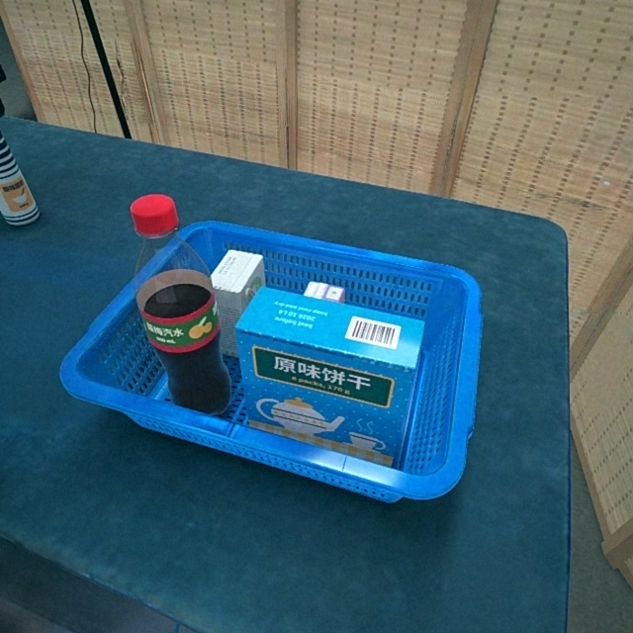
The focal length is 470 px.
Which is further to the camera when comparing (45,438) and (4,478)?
(45,438)

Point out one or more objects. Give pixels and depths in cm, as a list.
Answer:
- blue basket [451,297]: 50.7 cm
- cola bottle [164,264]: 34.8 cm

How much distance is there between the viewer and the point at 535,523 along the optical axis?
0.42m

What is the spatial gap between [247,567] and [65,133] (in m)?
0.98

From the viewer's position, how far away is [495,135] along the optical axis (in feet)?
3.86

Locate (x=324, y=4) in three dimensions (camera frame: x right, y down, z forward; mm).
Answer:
(22, -804, 1201)

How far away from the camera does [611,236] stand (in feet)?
3.78

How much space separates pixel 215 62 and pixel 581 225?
1.15 m

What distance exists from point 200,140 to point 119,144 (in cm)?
71.0

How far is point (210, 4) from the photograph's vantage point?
132.0 centimetres

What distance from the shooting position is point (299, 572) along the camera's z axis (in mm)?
387

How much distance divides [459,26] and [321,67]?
15.38 inches

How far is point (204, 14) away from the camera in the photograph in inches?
52.87

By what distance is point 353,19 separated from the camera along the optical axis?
1.19 meters

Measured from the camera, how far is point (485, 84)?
1.12 m

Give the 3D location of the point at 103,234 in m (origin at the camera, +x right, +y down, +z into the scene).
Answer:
(-0.333, -0.127, 0.728)

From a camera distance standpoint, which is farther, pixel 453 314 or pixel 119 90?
pixel 119 90
